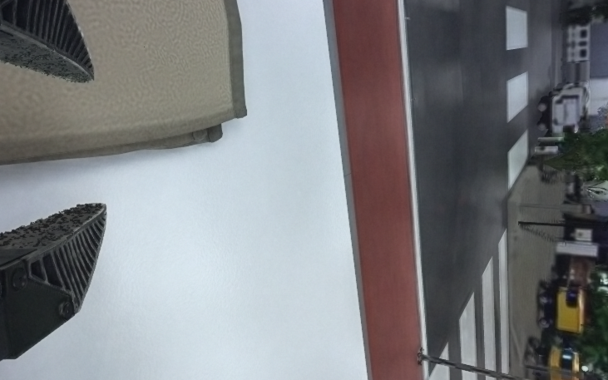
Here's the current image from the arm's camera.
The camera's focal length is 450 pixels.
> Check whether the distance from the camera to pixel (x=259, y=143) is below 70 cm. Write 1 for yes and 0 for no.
1
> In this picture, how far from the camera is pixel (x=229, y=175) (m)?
It's 0.37 m away.
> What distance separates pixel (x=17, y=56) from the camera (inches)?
It's roughly 6 in from the lens.
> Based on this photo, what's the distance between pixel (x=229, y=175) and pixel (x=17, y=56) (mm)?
Approximately 228 mm.
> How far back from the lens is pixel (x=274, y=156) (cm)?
Maybe 42 cm.
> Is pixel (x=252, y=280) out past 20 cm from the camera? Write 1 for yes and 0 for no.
1
